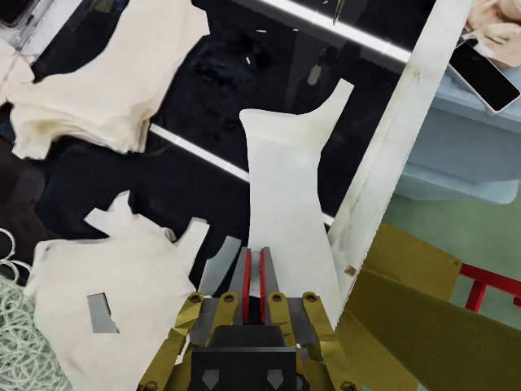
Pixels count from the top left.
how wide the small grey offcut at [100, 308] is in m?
The width across the small grey offcut at [100, 308] works out to 0.02 m.

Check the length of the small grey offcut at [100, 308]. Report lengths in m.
The longest side of the small grey offcut at [100, 308] is approximately 0.04 m.

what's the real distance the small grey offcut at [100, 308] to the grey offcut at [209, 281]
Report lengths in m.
The segment joining the small grey offcut at [100, 308] and the grey offcut at [209, 281] has a length of 0.10 m.

